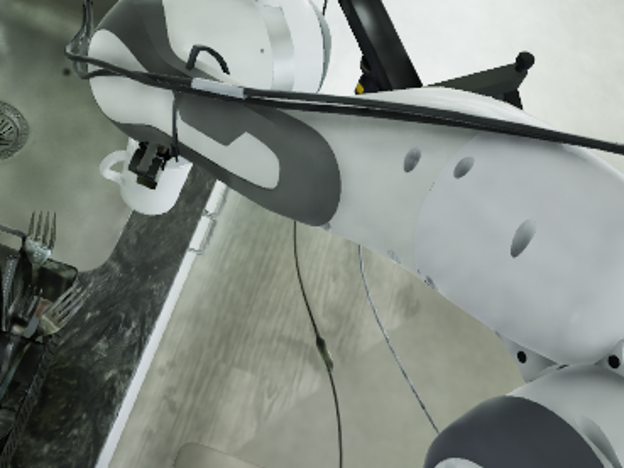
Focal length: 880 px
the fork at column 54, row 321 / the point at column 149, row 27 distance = 0.38 meters.
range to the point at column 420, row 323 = 2.25 meters.
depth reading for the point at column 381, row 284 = 2.28 meters.
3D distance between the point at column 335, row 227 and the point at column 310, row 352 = 1.63 meters.
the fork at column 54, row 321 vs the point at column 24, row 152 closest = The fork at column 54, row 321.
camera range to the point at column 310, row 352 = 2.11 meters.
